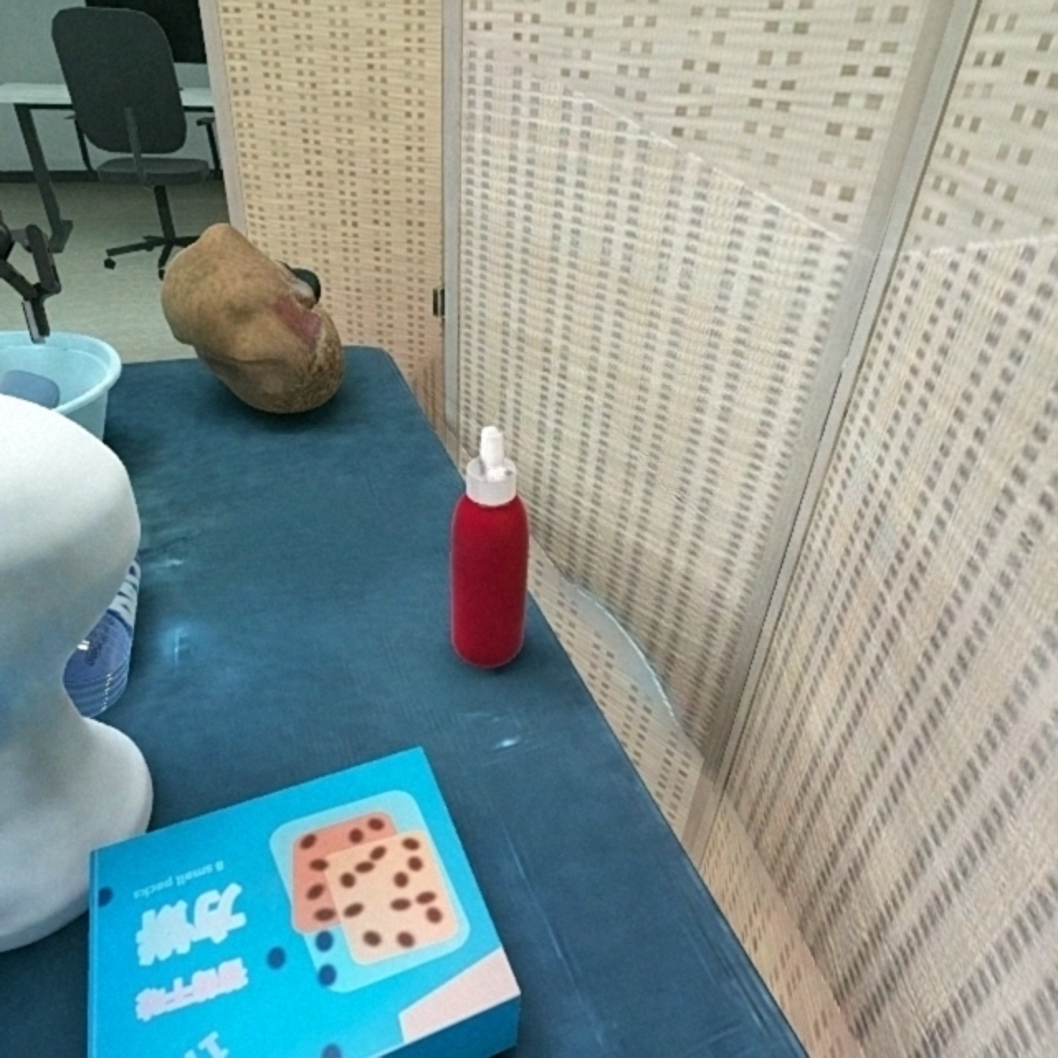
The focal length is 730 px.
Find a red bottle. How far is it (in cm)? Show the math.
Location: (490, 590)
Opposite edges: (451, 580), (527, 580)
Apparent size = 527 - 451 = 76 px
Physical size ≈ 5.2 cm
Distance = focal length · physical size / apparent size = 730 · 5.2 / 76 = 49.9 cm
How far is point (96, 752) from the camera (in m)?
0.40
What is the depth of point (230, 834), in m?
0.36
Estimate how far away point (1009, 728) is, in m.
0.34
